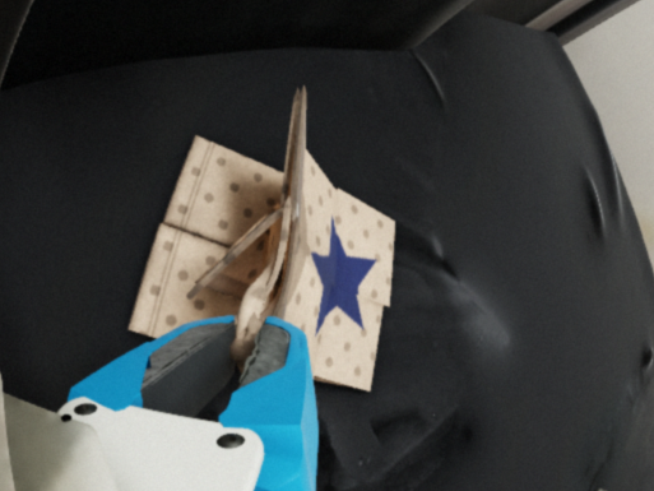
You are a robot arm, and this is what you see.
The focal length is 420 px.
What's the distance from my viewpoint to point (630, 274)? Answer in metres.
0.796 m from the camera.

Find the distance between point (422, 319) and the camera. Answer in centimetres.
Maybe 43.1 cm.

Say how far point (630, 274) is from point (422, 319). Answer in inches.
Roughly 27.8 in.

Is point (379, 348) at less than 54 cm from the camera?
Yes

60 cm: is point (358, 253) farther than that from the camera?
No

